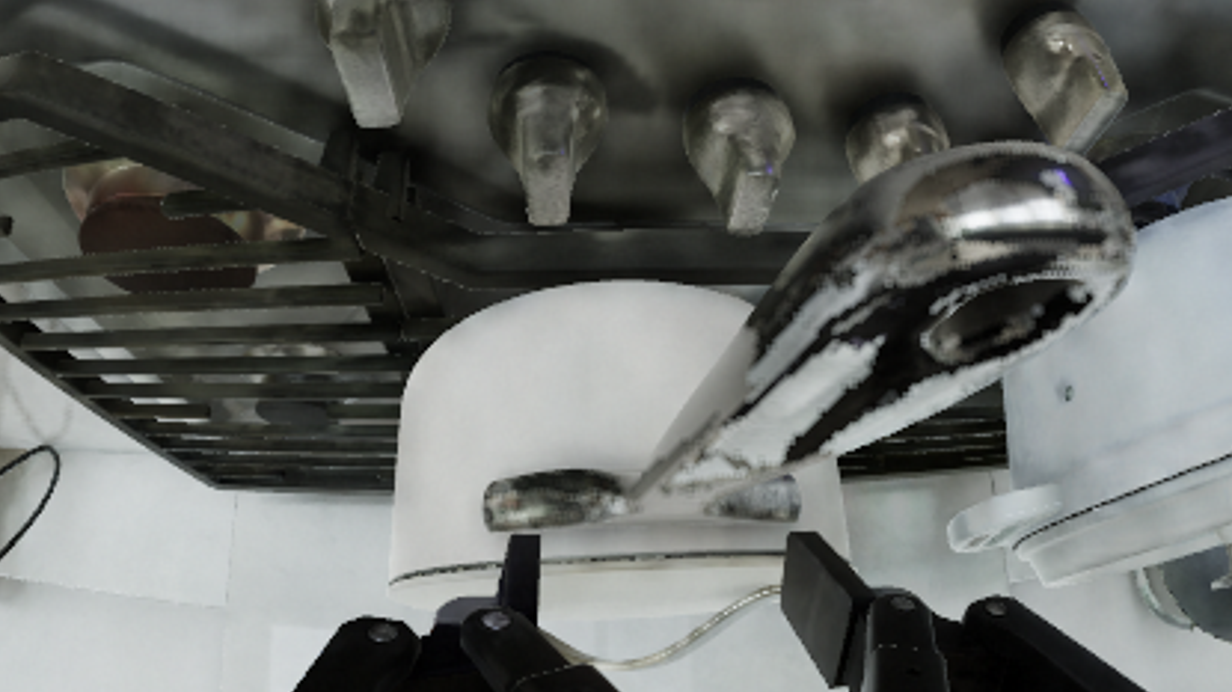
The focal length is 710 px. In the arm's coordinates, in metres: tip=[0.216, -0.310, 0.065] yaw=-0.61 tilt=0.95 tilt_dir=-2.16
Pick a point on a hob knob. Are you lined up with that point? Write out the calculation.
Hob knob: at (743, 182)
Spot straight below the gripper: (661, 507)
Offset right in the image ≈ 0.036 m
Offset up in the image ≈ -0.001 m
Image right, in the arm's axes = (cos(yaw), sin(yaw)) = (cos(-0.61), sin(-0.61)) = (0.820, -0.573)
Image up, in the arm's axes = (-sin(yaw), cos(yaw)) = (0.573, 0.820)
Move = offset right × image right + offset up × image up = 0.036 × (0.820, -0.573) + (-0.001) × (0.573, 0.820) = (0.029, -0.021) m
New position = tip + move = (0.216, -0.310) + (0.029, -0.021) = (0.245, -0.331) m
Length of the move = √(0.029² + (-0.021)²) = 0.036 m
Lined up (within 0.02 m)? 0.036 ≥ 0.02, so no
